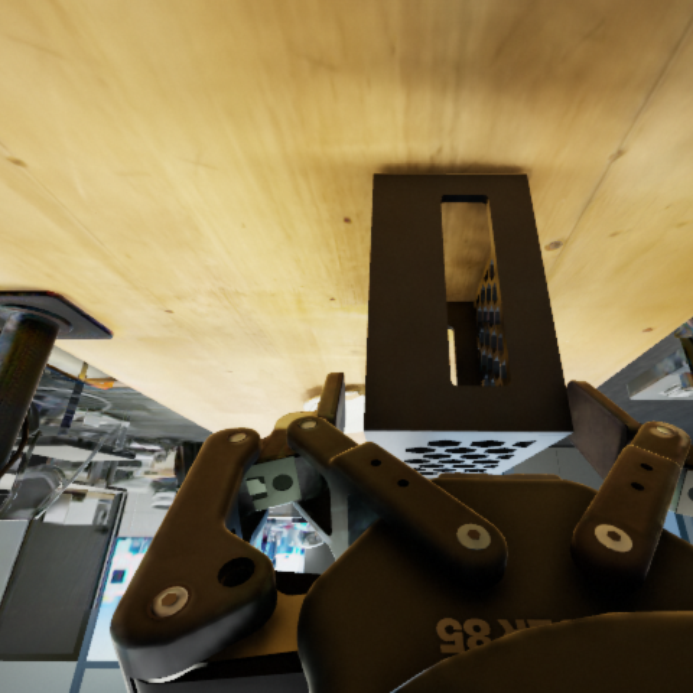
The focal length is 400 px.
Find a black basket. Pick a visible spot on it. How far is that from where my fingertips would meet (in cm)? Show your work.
Where the fingertips would meet: at (451, 380), depth: about 17.2 cm
Black basket: at (404, 344), depth: about 16.4 cm
Ahead = object depth - fingertip depth = 16.4 - 17.2 = -0.8 cm
Right of the fingertips: about -2.0 cm
Down from the fingertips: about -1.5 cm
Distance = sqrt(ahead^2 + right^2 + down^2) = sqrt((-0.8)^2 + (-2.0)^2 + (-1.5)^2) = 2.6 cm
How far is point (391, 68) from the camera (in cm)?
16.2
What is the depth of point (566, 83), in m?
0.17
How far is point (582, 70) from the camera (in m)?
0.16
